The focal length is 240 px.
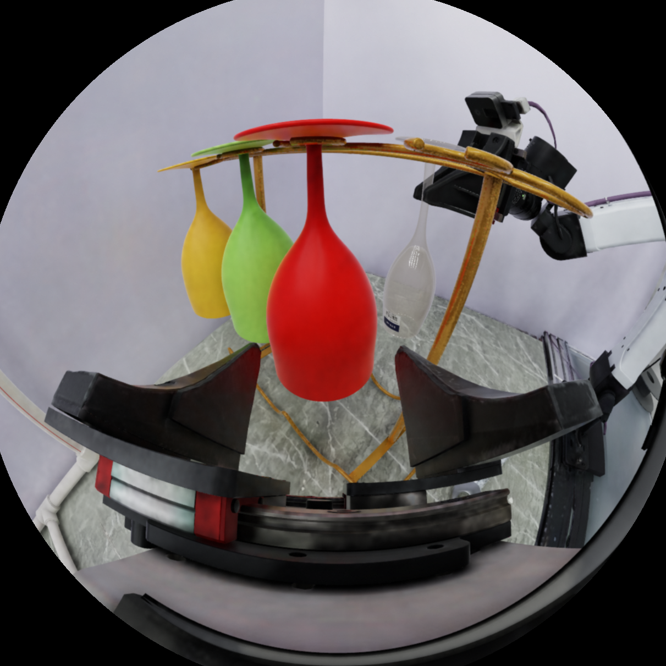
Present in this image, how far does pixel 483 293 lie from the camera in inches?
22.13

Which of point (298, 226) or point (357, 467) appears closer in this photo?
point (357, 467)

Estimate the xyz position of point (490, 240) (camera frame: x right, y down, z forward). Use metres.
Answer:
(0.380, -0.226, 0.471)

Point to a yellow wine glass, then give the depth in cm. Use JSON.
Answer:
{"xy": [212, 304], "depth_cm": 23.6}

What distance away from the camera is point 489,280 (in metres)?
0.53

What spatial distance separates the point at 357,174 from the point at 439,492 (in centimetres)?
69.4

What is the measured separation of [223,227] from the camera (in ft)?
0.70

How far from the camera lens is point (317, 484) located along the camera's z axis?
0.28m

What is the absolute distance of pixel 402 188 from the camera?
1.679 ft

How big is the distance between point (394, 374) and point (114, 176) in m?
0.55

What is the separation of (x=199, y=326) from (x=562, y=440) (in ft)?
2.46

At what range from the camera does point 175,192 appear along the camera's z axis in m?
0.29

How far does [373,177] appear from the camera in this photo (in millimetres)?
528

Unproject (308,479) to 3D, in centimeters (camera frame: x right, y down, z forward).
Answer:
(-3.2, 19.4, 28.0)

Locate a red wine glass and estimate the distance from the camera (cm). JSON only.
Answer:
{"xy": [320, 295], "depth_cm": 12.6}

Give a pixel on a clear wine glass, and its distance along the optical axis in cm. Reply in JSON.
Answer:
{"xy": [406, 319], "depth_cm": 25.9}

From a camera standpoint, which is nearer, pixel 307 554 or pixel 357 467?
pixel 307 554

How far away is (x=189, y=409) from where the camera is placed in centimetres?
7.1

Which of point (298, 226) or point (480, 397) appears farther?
point (298, 226)

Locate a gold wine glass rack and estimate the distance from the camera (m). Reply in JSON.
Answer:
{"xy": [504, 168], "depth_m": 0.042}

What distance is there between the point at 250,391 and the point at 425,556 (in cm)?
12.7
